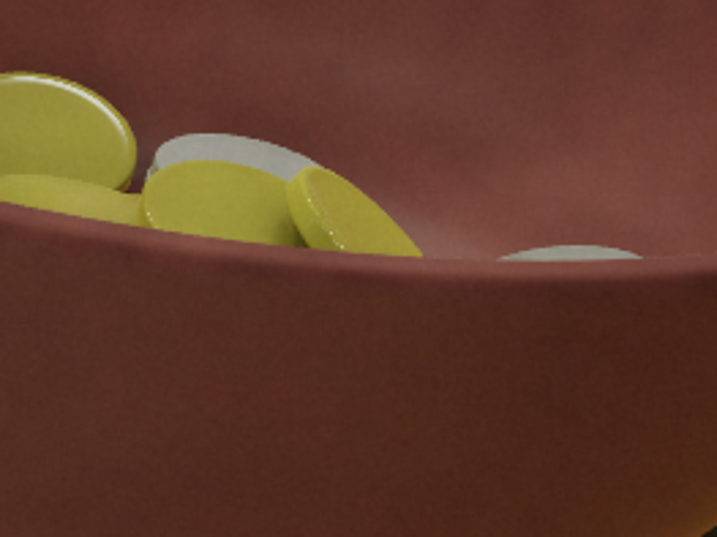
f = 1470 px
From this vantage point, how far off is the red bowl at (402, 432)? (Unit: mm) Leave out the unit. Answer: 100
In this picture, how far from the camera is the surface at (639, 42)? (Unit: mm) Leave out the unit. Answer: 223
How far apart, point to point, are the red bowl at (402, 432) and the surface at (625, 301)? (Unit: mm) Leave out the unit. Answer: 17
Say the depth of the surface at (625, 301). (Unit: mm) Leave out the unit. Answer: 97
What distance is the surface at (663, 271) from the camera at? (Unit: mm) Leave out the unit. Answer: 97
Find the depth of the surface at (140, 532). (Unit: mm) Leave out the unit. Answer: 106
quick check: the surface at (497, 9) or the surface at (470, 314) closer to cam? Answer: surface at (470, 314)
